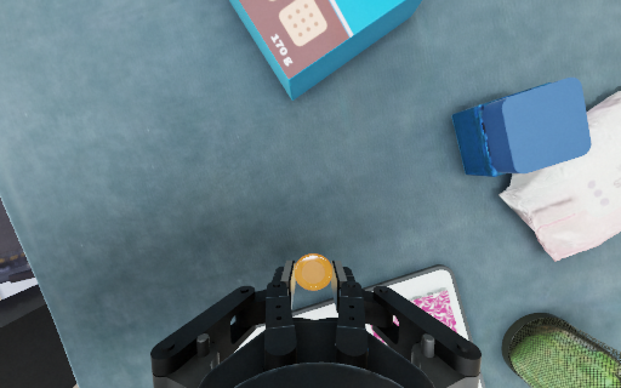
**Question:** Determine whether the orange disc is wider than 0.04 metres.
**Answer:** No

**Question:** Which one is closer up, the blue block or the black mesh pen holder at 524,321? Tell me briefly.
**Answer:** Should be the blue block.

